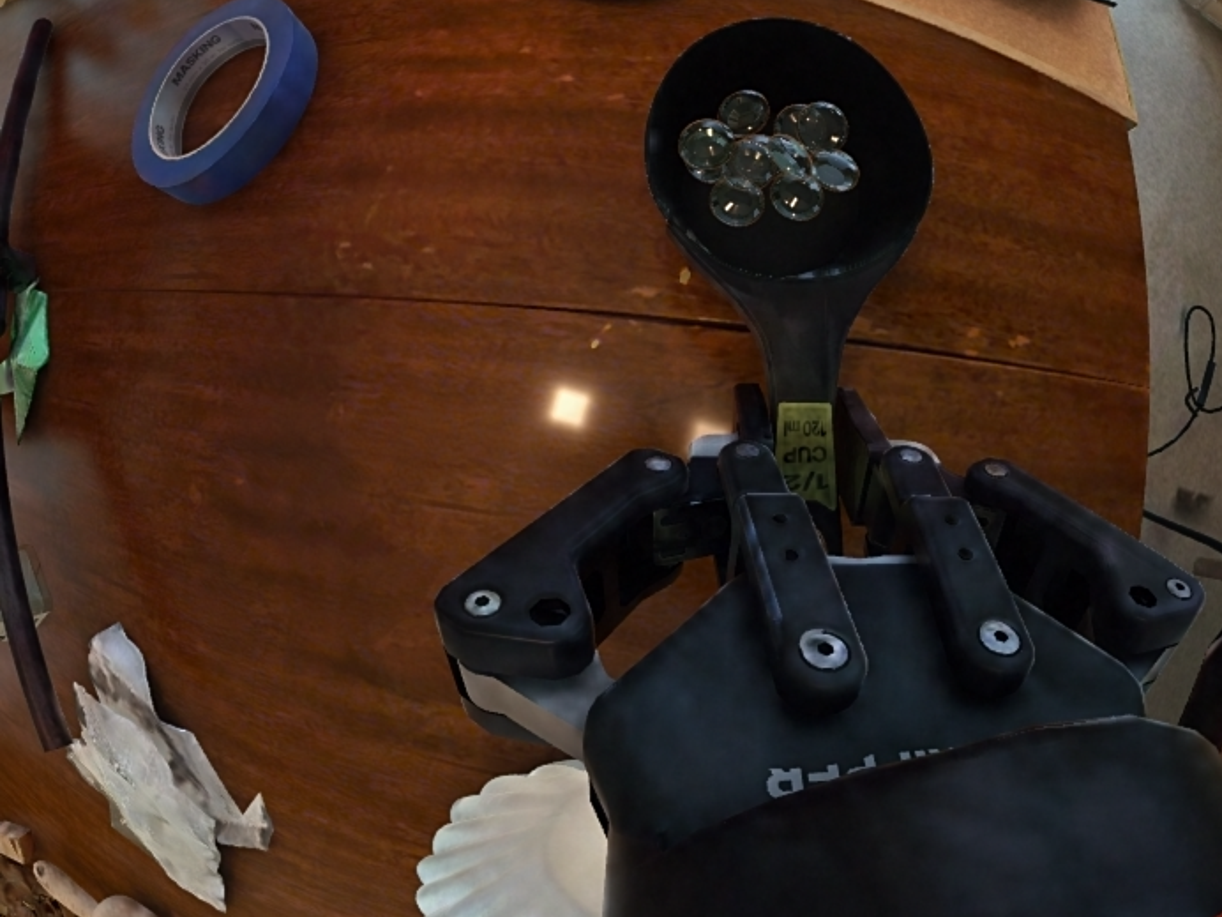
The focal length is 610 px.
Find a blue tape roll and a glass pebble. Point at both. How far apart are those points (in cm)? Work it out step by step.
Blue tape roll: at (200, 177), depth: about 19.7 cm
Glass pebble: at (802, 202), depth: about 18.2 cm
Offset in the image plane: about 25.1 cm
Depth offset = 19.7 - 18.2 = 1.5 cm
Straight-line distance = sqrt(offset in the image plane^2 + depth offset^2) = sqrt(25.1^2 + 1.5^2) = 25.1 cm
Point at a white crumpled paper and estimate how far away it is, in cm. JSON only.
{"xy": [156, 780], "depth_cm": 17.2}
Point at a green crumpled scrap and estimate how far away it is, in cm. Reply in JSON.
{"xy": [34, 333], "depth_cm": 21.1}
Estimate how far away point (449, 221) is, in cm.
21.6
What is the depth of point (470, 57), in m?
0.221
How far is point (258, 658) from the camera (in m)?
0.206
